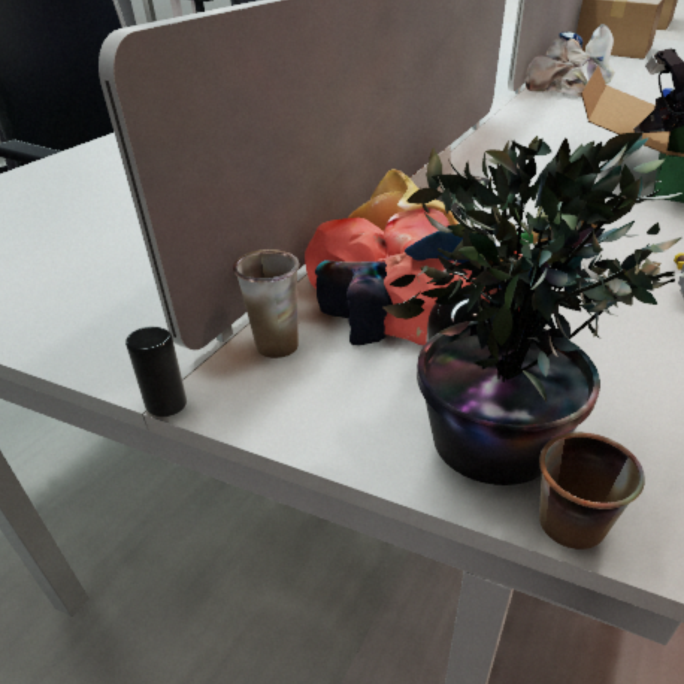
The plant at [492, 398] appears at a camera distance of 53.8 centimeters.
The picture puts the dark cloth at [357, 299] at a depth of 72.1 centimeters.
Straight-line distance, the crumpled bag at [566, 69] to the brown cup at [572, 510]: 165.8 centimeters.
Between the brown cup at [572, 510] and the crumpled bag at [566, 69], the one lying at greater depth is the crumpled bag.
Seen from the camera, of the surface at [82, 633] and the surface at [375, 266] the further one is the surface at [82, 633].
